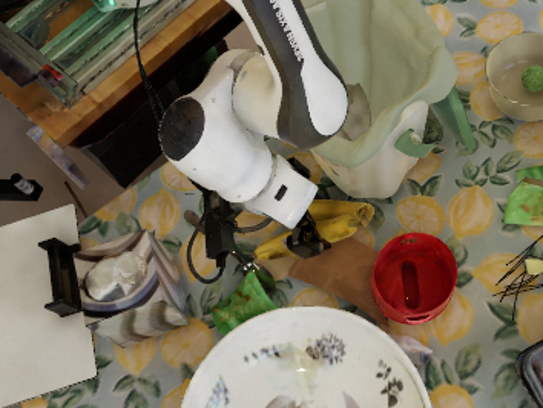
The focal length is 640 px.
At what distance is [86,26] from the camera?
1138 millimetres

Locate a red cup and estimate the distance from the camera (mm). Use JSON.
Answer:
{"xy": [402, 287], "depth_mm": 914}

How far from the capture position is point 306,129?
690 millimetres

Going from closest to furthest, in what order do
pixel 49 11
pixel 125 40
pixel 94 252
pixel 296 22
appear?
pixel 296 22, pixel 94 252, pixel 125 40, pixel 49 11

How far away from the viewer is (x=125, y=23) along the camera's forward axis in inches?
44.34

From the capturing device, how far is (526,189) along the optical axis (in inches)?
37.28

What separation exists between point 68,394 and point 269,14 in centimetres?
64.7

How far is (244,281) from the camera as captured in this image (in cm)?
96.4

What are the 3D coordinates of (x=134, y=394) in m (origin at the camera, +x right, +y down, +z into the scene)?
(-0.198, 0.277, 0.939)

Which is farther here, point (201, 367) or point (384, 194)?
point (384, 194)

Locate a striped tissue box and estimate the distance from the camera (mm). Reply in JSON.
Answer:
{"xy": [117, 301], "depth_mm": 864}

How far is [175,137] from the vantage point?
708mm

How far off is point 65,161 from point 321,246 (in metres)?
0.532

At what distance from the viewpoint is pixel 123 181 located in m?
1.818

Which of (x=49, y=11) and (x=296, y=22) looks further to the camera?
(x=49, y=11)

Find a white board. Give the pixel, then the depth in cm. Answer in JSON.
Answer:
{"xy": [3, 307], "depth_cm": 103.2}

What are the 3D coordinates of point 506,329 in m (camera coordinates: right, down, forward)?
(0.331, 0.176, 0.880)

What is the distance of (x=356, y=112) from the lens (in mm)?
1007

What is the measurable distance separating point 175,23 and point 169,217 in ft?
1.192

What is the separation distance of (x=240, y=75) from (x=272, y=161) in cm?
11.8
